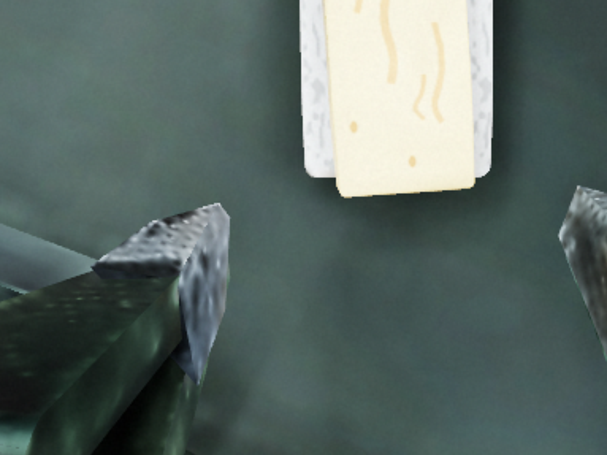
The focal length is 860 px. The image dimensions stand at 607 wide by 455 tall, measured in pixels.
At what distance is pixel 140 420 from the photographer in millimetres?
121

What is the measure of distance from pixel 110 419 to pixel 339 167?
2.89 inches

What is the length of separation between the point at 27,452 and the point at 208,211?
2.47 inches

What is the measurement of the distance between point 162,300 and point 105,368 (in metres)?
0.019

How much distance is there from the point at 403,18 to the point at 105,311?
78 mm

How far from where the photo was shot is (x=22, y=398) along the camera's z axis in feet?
0.273

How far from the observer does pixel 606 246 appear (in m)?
0.121

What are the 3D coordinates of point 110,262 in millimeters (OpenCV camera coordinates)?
(-26, 5, 117)

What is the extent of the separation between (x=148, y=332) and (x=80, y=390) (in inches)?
0.80

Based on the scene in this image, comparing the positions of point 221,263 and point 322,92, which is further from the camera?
point 322,92

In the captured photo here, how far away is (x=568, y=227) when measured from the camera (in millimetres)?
133

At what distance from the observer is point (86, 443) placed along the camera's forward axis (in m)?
0.091

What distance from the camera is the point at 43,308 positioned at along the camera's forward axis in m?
0.105

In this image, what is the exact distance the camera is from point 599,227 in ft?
0.405

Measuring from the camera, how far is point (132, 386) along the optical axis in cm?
10.4

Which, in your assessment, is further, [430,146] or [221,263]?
[430,146]

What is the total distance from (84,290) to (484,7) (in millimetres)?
92

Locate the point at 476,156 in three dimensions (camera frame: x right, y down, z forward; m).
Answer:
(0.034, -0.014, 0.165)

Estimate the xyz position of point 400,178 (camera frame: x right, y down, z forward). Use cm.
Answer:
(1.8, -0.9, 15.8)

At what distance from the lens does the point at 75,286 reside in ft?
0.371
